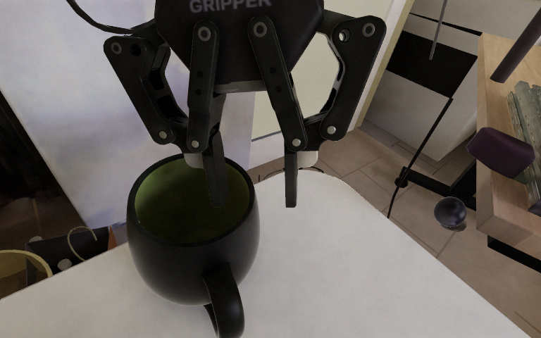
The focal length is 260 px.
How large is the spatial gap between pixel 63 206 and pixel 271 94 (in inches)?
54.50

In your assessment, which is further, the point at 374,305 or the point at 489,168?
the point at 489,168

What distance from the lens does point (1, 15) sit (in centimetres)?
51.1

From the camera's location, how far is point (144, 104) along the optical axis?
5.47 inches

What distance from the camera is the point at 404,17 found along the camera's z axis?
1450mm

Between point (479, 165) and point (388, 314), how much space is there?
0.911ft

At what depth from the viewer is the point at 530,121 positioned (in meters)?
0.39

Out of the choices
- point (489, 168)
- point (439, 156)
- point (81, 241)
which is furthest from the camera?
point (439, 156)

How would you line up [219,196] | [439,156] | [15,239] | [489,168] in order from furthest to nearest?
[439,156], [15,239], [489,168], [219,196]

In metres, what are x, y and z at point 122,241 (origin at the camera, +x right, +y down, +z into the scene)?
(-0.606, 0.300, 1.054)

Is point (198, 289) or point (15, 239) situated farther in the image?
point (15, 239)

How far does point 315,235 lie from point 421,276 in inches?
4.72

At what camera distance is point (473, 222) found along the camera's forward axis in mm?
1371

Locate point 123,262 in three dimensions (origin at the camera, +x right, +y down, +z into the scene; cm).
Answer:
(-14.4, 9.1, 25.1)

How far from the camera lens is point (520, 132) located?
40.2 centimetres

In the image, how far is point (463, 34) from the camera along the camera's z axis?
139.7cm

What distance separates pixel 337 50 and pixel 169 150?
930mm

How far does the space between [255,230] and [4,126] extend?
1.39 metres

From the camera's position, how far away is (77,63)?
0.63 meters

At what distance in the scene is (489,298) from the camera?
1071 mm

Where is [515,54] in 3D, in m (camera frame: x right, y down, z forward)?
(0.538, -0.251, 0.562)

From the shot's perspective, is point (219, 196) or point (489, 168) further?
point (489, 168)

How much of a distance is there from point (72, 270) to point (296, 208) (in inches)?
9.41
